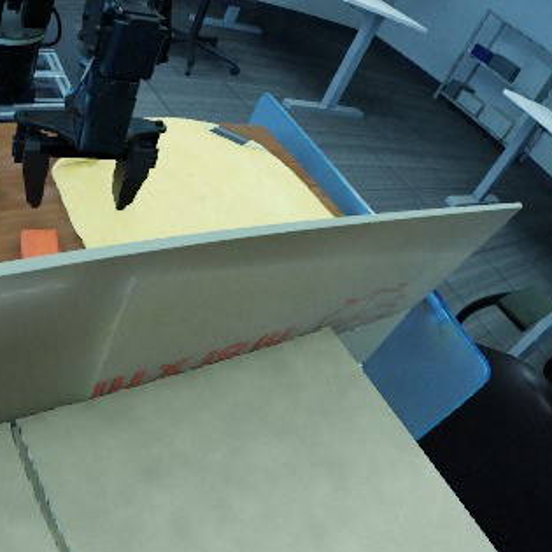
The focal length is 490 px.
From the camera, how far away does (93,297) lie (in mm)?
178

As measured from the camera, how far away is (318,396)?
1.102ft

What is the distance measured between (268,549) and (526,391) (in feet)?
2.894

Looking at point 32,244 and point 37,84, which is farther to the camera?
point 37,84

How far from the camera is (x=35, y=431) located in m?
0.235

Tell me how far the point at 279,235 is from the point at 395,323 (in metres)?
0.337

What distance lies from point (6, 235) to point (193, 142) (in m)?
0.270

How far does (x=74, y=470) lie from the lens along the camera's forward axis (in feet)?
0.756

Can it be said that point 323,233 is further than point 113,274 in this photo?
Yes

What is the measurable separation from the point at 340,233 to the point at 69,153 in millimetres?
179

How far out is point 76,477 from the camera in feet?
0.748

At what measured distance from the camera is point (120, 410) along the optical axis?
0.878 feet

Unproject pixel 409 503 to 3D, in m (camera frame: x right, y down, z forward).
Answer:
(0.090, 0.154, 0.298)

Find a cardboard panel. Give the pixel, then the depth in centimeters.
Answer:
(18, 337), 17.3 centimeters

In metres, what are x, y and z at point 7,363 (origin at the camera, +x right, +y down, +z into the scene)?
(-0.114, 0.037, 0.184)

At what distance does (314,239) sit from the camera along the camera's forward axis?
0.235m

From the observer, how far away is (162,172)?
0.490 m

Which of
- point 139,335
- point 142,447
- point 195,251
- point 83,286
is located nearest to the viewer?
point 83,286
